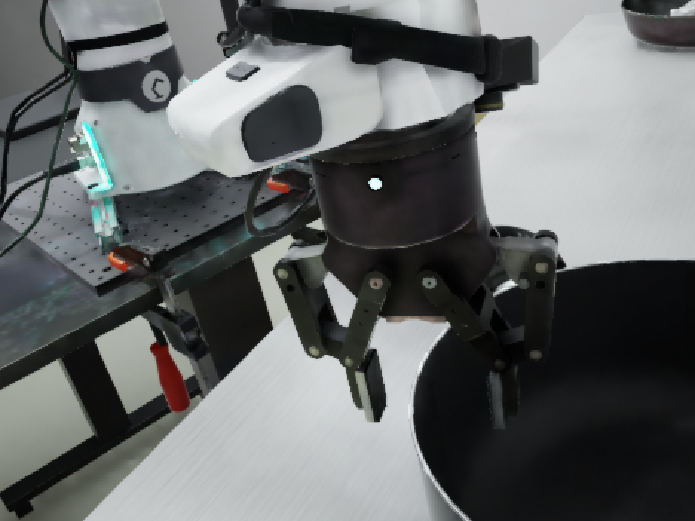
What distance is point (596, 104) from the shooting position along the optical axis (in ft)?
3.32

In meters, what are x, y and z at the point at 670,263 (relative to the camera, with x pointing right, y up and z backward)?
(0.193, -0.002, -0.439)

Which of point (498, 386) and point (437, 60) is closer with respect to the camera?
point (437, 60)

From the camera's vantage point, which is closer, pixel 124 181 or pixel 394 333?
pixel 394 333

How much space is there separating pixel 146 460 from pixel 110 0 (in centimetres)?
48.1

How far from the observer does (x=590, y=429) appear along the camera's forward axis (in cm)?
46.9

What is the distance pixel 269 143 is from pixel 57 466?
186.0 cm

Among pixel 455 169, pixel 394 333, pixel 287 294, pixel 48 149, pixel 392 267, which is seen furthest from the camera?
pixel 48 149

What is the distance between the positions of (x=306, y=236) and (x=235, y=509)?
44.1 centimetres

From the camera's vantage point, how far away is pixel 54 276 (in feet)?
2.61

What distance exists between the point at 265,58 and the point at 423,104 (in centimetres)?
6.4

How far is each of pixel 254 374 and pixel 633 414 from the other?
0.29 m

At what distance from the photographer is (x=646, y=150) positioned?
0.84 m

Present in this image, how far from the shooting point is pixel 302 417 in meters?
0.54

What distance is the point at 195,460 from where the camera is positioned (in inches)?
20.53

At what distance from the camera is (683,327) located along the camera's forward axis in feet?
1.49

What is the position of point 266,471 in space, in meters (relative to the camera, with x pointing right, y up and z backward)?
(-0.055, -0.143, -0.498)

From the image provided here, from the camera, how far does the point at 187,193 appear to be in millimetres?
900

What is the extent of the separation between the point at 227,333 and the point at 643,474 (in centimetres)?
54.9

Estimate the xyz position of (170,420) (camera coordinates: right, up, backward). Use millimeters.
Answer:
(-504, -456, -2085)

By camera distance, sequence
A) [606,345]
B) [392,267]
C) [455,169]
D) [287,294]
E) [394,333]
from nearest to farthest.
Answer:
1. [455,169]
2. [392,267]
3. [287,294]
4. [606,345]
5. [394,333]

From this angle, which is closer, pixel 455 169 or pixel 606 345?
pixel 455 169

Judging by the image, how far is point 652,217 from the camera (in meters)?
0.70
